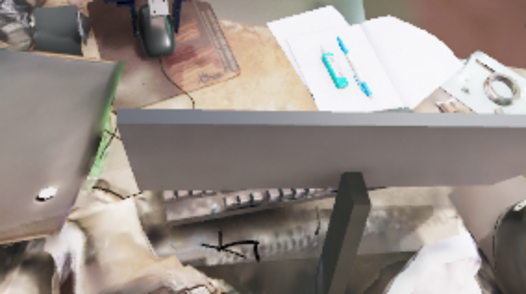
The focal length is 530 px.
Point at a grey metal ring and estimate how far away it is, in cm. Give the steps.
Pixel: (508, 80)
Endpoints: (488, 75), (514, 102)
Size in the image = √((514 - 488)² + (102 - 75)²) = 37 px
Actual size ≈ 6.6 cm
Depth = focal length × actual size / size in the image = 530 × 6.6 / 37 = 94.5 cm
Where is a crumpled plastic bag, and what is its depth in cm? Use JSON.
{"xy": [113, 267], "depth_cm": 65.6}
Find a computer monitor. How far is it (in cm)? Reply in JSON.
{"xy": [260, 150], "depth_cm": 49.6}
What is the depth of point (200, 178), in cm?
60.1
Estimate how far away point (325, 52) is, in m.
0.953
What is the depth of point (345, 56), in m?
0.966
